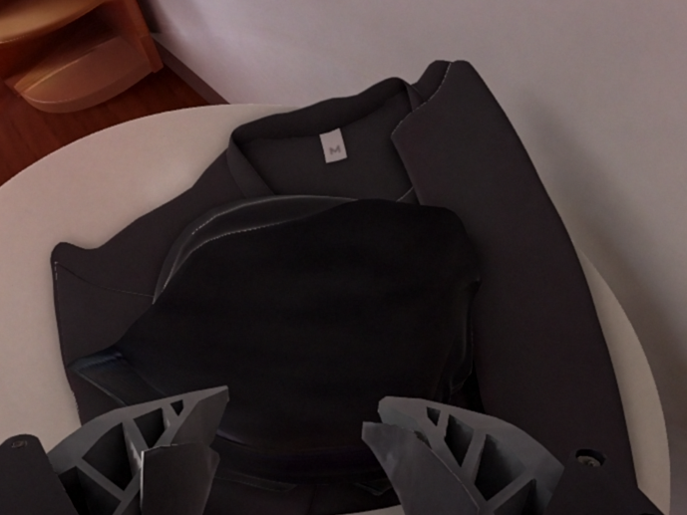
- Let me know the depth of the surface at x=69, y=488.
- 5.6cm
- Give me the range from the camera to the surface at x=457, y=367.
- 24.7cm
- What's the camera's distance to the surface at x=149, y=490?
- 5.6cm
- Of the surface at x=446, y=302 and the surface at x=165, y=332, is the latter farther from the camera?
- no
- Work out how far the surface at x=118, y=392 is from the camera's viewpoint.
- 21.5cm
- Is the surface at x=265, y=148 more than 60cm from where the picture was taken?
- no
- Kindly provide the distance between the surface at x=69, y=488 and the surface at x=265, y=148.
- 29.0cm
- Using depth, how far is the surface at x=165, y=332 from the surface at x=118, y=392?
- 5.9cm
